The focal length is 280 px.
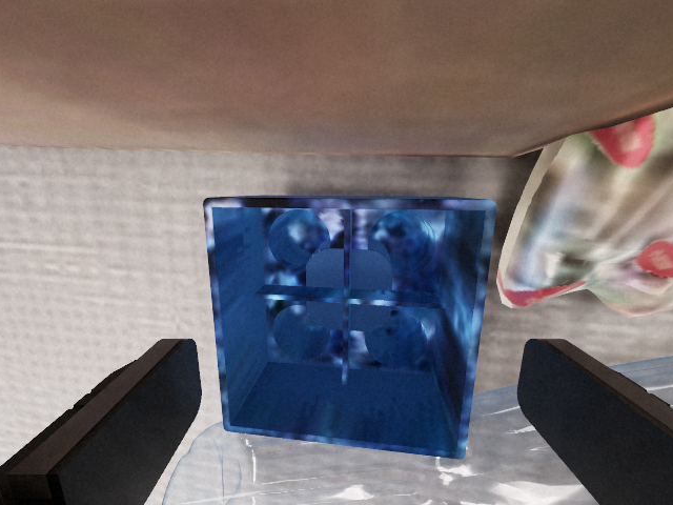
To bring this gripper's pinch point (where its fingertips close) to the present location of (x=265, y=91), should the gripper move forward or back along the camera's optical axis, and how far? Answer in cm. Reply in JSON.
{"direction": "back", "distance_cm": 3.8}

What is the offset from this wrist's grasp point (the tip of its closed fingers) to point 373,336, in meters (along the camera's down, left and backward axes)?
(0.004, -0.009, -0.034)

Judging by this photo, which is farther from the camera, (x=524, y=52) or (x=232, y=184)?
(x=232, y=184)

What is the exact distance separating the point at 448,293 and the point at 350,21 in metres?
0.071

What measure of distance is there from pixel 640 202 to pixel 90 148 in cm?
18.3

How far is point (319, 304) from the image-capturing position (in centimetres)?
9.7

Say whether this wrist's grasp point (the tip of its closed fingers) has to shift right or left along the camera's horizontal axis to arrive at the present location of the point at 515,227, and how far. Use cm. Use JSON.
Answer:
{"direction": "right", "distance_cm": 4.7}

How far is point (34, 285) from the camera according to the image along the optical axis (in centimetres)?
13.9

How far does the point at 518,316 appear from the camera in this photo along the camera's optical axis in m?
0.115

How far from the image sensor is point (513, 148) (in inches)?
3.38

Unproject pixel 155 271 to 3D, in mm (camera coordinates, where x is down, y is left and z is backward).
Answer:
(9, 84, -130)

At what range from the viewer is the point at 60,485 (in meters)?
0.036

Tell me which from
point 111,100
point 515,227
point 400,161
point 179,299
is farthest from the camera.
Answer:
point 179,299

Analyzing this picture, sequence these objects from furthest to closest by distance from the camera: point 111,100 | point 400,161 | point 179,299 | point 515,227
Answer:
point 179,299
point 400,161
point 515,227
point 111,100

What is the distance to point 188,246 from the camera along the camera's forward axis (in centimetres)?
12.5

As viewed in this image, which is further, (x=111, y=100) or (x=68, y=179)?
(x=68, y=179)

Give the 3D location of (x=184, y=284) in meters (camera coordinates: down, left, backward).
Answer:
(0.015, 0.070, -0.129)

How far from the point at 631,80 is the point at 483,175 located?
7.1cm

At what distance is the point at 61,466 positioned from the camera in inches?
1.44

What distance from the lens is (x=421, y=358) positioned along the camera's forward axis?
9.7 cm

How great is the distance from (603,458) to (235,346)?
8.2cm

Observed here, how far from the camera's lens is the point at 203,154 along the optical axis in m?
0.116

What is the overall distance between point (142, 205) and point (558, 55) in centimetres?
14.3

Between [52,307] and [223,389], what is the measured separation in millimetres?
133

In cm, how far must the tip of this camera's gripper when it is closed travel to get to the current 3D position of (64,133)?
11.2

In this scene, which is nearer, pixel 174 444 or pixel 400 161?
pixel 174 444

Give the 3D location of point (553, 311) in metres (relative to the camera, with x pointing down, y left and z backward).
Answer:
(0.024, -0.085, -0.113)
